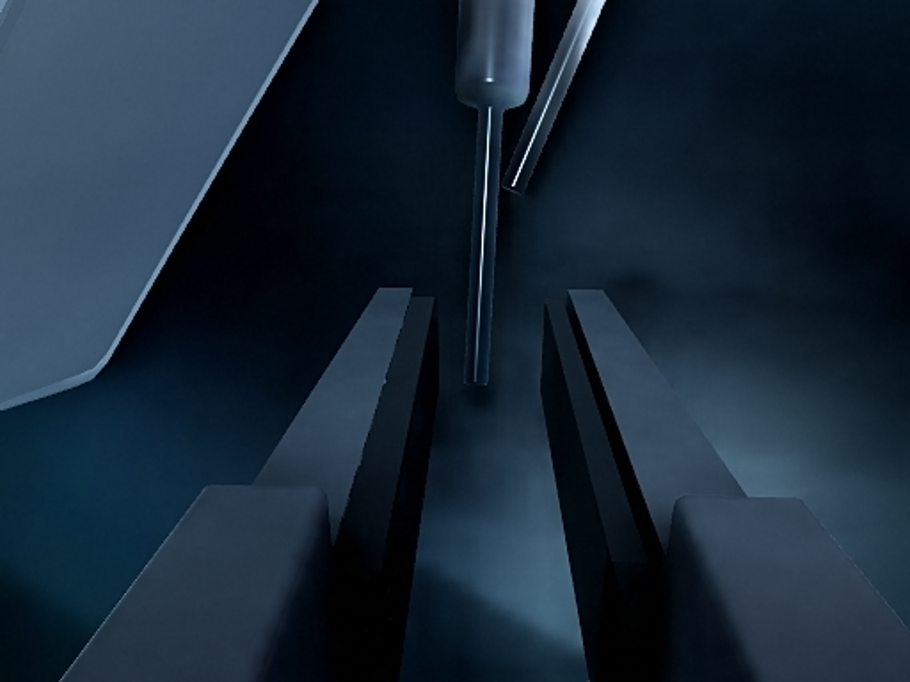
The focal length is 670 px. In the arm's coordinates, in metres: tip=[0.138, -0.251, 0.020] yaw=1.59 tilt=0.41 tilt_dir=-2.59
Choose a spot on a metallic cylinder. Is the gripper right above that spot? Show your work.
Metallic cylinder: pixel (480, 41)
Spot straight below the gripper: (515, 337)
Offset right in the picture ~ -0.004 m
Offset up in the picture ~ 0.040 m
Picture right, in the arm's axes = (cos(yaw), sin(yaw)) = (cos(1.59), sin(1.59)) = (-0.019, 1.000)
Picture up, in the arm's axes = (-sin(yaw), cos(yaw)) = (-1.000, -0.019)
Move = offset right * picture right + offset up * picture up = -0.004 * (-0.019, 1.000) + 0.040 * (-1.000, -0.019) = (-0.040, -0.005) m
New position = tip + move = (0.138, -0.251) + (-0.040, -0.005) = (0.098, -0.256) m
Distance to move = sqrt((-0.040)**2 + (-0.005)**2) = 0.040 m
Lined up (within 0.02 m)? 0.040 >= 0.02, so no
